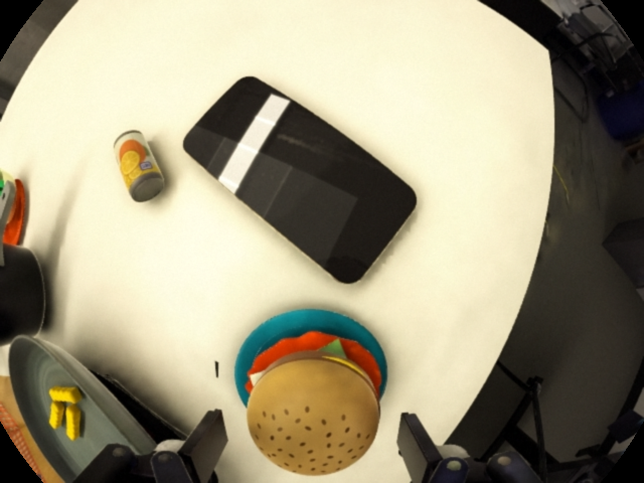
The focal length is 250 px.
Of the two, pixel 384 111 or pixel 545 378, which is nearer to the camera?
pixel 384 111

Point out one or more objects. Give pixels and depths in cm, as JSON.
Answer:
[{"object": "small toy can", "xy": [145, 168], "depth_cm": 13.5}, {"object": "yellow stick", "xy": [78, 394], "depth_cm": 11.0}, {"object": "black smartphone", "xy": [283, 140], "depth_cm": 14.4}, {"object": "toy hamburger", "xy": [309, 399], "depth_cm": 9.0}]

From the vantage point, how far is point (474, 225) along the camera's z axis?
0.158m

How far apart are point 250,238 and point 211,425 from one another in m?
0.110

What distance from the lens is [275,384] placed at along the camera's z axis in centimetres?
9.6

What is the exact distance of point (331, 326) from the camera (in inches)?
5.82

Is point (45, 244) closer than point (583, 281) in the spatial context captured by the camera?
Yes

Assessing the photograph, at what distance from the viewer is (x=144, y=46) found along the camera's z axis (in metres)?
0.166

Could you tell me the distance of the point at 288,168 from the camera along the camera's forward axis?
0.143 metres

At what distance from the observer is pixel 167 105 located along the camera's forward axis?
0.162 meters

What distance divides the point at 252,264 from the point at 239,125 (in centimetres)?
9.0

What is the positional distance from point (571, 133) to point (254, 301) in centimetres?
191.2

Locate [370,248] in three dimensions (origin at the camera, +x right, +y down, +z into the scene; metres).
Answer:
(0.028, 0.004, 0.142)

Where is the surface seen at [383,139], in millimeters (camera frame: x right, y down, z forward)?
(42, -70, 161)

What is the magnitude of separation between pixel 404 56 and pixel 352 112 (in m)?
0.078

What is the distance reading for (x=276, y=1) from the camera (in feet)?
0.549

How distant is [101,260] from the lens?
0.156 metres

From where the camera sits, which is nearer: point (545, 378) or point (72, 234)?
point (72, 234)
